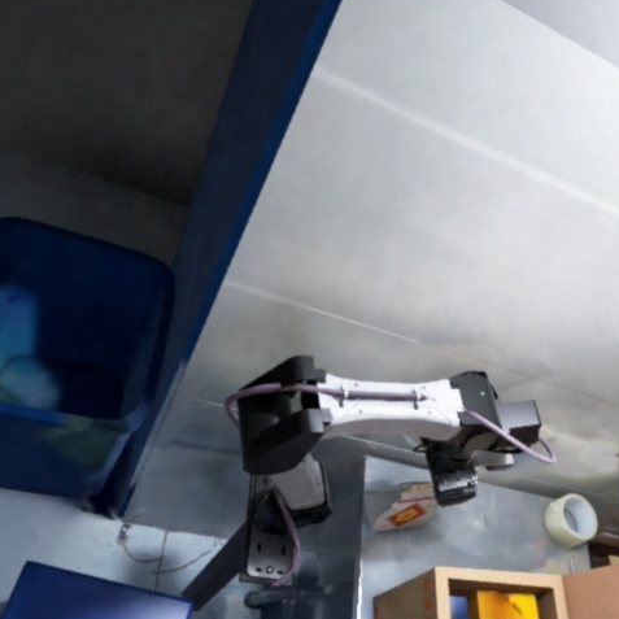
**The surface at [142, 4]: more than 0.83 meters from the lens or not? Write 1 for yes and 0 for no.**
1

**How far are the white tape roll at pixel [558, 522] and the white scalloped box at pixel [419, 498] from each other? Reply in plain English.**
0.36 meters or so.

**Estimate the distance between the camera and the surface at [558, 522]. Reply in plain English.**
Looks like 1.19 meters.

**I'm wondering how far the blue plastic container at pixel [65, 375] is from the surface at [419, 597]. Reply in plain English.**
Roughly 1.18 meters in a straight line.

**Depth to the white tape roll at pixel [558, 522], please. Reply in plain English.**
1.19 meters.

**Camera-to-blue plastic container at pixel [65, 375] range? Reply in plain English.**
The depth is 1.75 meters.

